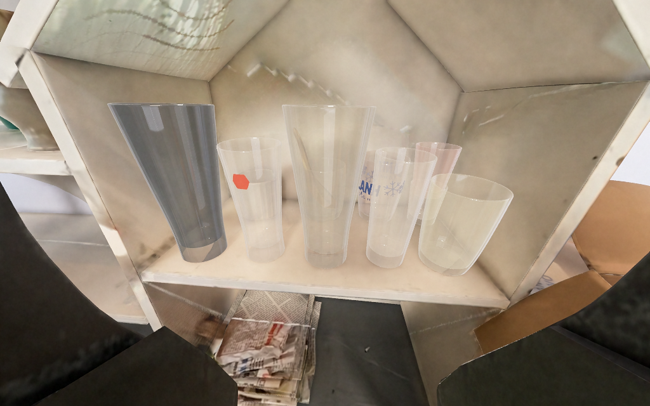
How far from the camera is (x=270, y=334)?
1.380 feet

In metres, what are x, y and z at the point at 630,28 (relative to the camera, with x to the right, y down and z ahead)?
(0.172, -0.098, 0.120)

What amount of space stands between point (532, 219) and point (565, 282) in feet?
0.21

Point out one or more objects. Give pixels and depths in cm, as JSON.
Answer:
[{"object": "translucent cup", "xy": [463, 231], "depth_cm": 20.9}, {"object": "plain clear glass", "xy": [398, 212], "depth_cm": 21.2}, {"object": "clear slim glass", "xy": [261, 215], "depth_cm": 22.5}, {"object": "tall blue-grey glass", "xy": [179, 150], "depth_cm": 19.2}, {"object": "clear tall glass", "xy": [326, 151], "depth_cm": 17.7}]

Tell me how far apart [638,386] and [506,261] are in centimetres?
25.2

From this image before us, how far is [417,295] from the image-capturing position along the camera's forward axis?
22.1 centimetres

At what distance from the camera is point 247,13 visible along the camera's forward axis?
25.7cm

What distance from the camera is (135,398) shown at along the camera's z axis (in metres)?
0.04

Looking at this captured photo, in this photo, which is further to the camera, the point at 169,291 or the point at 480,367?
the point at 169,291

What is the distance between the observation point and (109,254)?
0.37 metres

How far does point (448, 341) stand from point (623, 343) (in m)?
0.36

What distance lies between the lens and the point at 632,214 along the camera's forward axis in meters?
0.21

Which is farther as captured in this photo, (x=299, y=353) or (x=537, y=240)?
(x=299, y=353)

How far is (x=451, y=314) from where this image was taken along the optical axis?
312 millimetres

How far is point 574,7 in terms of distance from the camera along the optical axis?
0.13 m

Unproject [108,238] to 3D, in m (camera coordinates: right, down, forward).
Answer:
(-0.217, 0.036, 0.213)

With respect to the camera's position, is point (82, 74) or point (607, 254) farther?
point (607, 254)

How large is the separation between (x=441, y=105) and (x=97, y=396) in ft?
1.35
